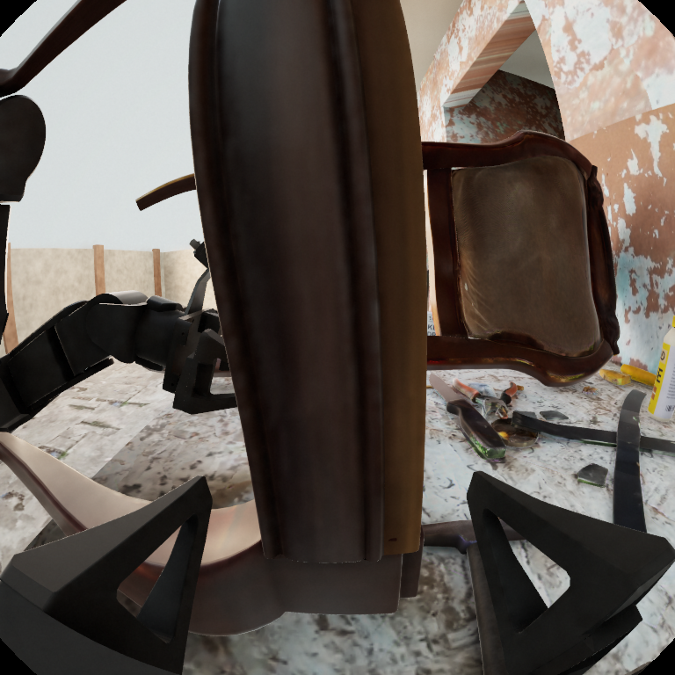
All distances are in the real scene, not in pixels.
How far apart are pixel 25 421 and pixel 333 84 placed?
1.528ft

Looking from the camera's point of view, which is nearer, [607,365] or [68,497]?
[68,497]

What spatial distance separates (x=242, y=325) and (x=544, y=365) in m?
0.573

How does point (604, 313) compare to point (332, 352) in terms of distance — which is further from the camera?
point (604, 313)

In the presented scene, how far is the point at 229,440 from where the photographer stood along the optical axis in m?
0.369

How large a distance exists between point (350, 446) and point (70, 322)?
304 millimetres

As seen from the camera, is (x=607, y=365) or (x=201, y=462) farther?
(x=607, y=365)

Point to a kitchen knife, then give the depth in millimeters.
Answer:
[461,406], 424 millimeters

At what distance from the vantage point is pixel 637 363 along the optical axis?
0.519m

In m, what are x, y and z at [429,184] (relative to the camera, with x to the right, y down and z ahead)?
(0.168, -0.280, 0.506)

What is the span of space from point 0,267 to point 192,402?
1.132 ft

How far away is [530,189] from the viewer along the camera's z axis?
481 millimetres

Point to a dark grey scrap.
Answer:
(598, 480)

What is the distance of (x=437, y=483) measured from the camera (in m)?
0.283

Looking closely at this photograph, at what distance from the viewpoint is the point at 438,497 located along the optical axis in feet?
0.858

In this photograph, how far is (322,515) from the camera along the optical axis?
98 millimetres

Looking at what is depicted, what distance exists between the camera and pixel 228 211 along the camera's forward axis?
0.253 ft

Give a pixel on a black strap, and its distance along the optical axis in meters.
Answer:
[572,435], 0.323 meters

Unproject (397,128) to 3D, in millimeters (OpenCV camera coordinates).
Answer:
(16, -54, 67)

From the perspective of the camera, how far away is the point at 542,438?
341 mm
